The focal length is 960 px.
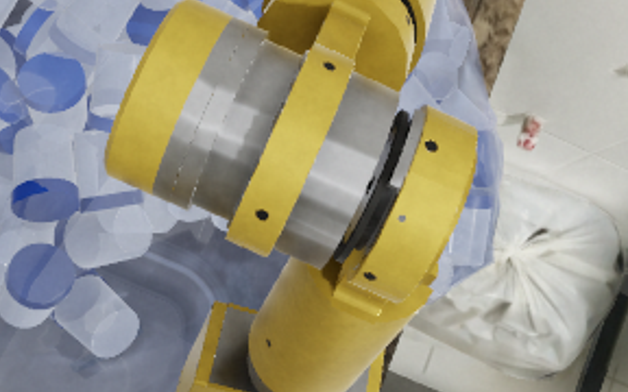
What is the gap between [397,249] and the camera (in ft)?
0.938

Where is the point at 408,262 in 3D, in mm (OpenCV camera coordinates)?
(28, 20, 287)

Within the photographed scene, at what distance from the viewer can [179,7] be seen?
289 millimetres

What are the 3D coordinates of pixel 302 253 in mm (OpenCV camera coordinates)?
(-3, 17, 299)

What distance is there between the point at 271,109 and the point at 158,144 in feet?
0.113

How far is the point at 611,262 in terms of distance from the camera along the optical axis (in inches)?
57.97

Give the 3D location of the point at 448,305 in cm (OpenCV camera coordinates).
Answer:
(19.5, 15.8, 140.4)

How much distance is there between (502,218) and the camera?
1.407 metres

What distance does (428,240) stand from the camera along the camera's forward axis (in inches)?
11.17

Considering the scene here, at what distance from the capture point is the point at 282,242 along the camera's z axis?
0.974 ft

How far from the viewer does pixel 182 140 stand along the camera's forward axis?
28.0 cm

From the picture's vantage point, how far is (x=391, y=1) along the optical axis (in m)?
0.350

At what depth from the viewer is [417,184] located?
0.926 feet
